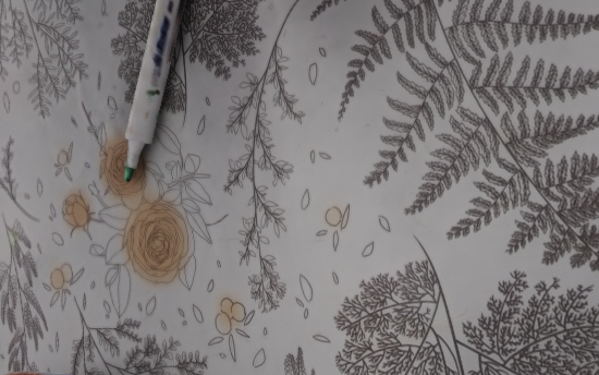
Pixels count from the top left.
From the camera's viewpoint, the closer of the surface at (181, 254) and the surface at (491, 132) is the surface at (491, 132).
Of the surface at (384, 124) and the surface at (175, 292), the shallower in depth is the surface at (384, 124).
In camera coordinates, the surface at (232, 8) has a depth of 10.5 inches.
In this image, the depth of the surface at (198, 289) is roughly 10.9 inches.
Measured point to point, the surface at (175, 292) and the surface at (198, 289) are 0.5 inches apart.
